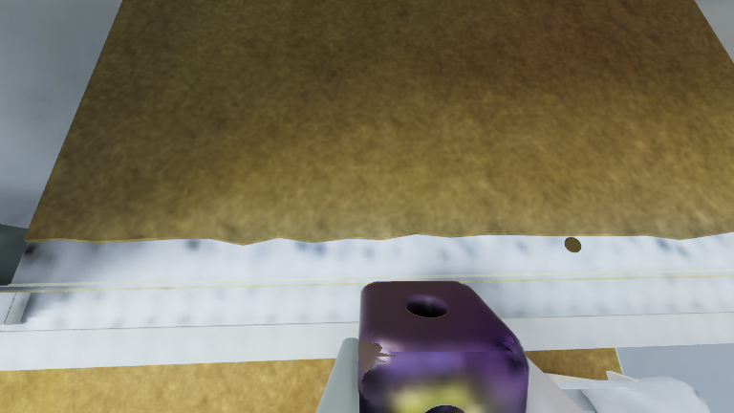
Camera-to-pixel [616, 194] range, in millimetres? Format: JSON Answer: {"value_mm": 159}
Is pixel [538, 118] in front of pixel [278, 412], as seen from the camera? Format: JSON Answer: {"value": true}
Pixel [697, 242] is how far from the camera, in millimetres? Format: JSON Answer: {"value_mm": 153}
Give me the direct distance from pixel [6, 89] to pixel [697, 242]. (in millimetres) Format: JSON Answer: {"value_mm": 398}
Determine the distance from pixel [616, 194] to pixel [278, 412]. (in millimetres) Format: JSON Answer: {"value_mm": 407}
